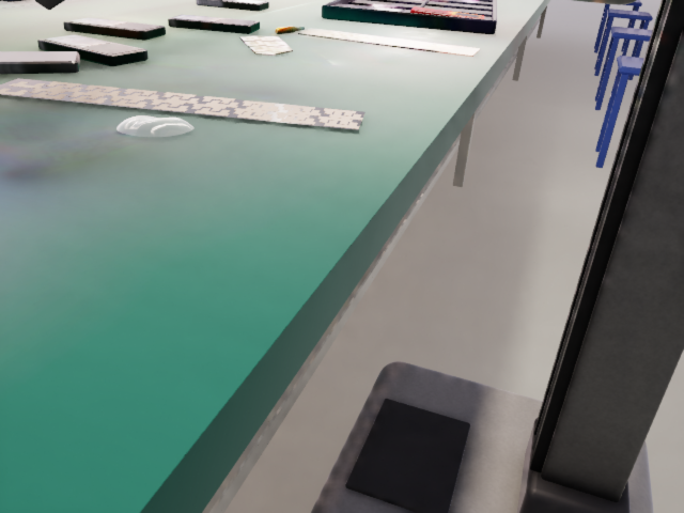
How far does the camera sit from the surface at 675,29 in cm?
52.5 centimeters
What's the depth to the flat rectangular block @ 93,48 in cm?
65.2 centimeters
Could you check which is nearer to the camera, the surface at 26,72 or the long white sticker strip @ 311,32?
the surface at 26,72
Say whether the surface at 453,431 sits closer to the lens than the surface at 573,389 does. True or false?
false
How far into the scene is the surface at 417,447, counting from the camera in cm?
93.0 centimeters
